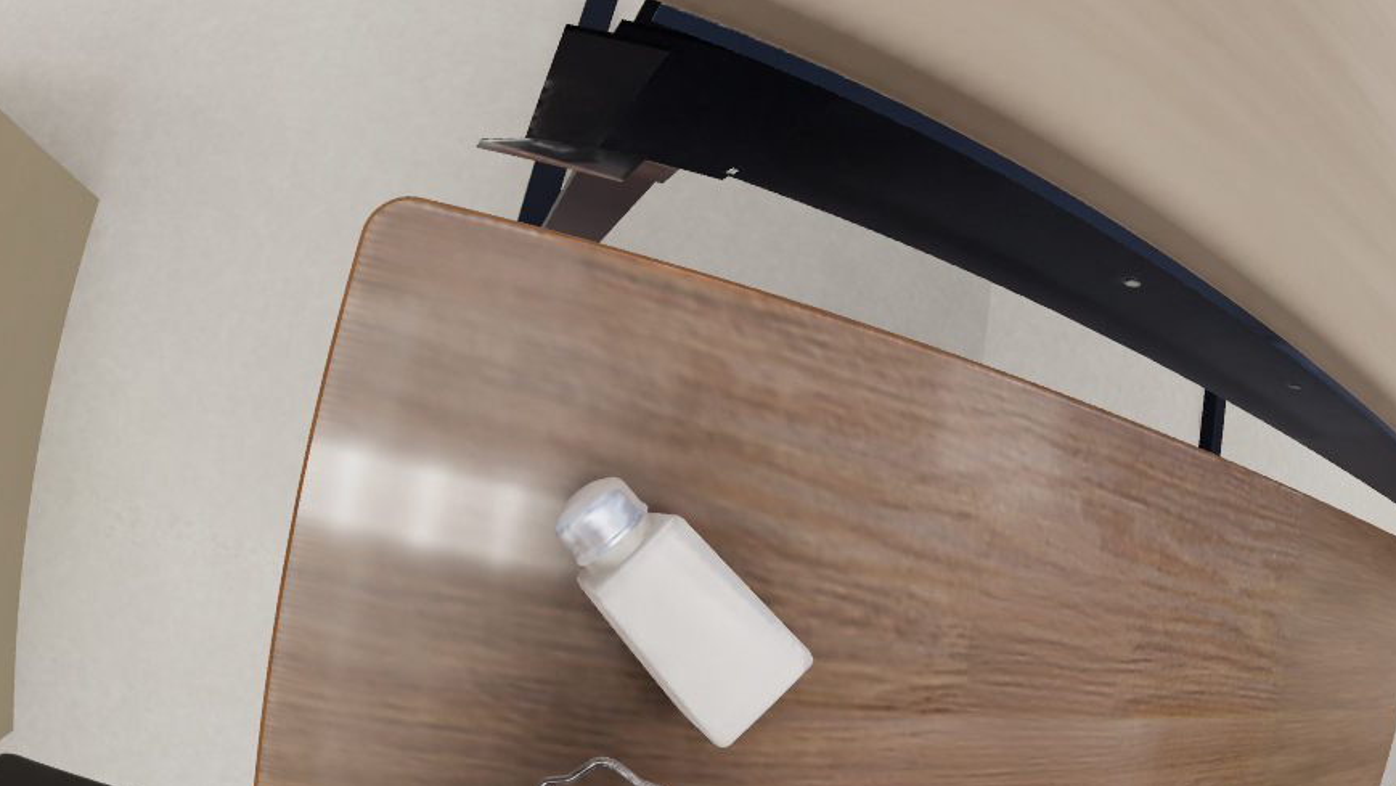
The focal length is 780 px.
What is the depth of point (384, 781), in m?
0.208
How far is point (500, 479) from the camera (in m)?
0.219
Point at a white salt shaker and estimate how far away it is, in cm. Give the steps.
Pixel: (636, 592)
Opposite edges: (570, 497), (770, 707)
Apparent span = √((770 - 570)² + (707 - 497)²) = 290 px
Actual span ≈ 7.8 cm
Depth = focal length · actual span / apparent span = 780 · 7.8 / 290 = 21.0 cm
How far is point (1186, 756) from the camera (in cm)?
30.1
